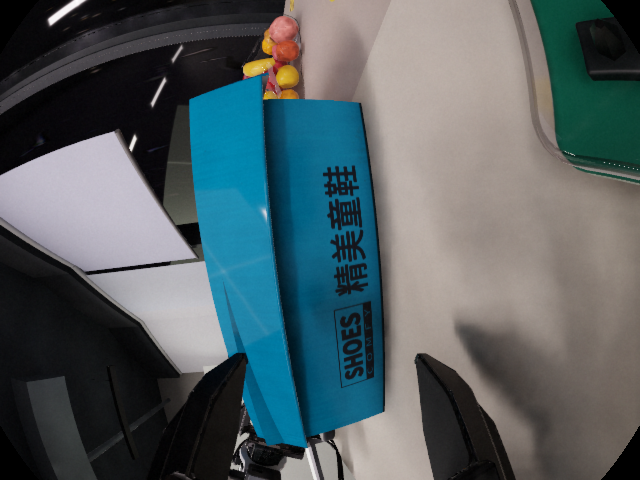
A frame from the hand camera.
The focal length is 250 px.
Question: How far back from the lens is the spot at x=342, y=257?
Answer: 14.9 centimeters.

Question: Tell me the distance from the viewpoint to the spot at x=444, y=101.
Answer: 8.3 centimeters.

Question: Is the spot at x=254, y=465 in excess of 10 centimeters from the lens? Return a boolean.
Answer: True

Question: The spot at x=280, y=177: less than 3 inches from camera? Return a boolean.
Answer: False

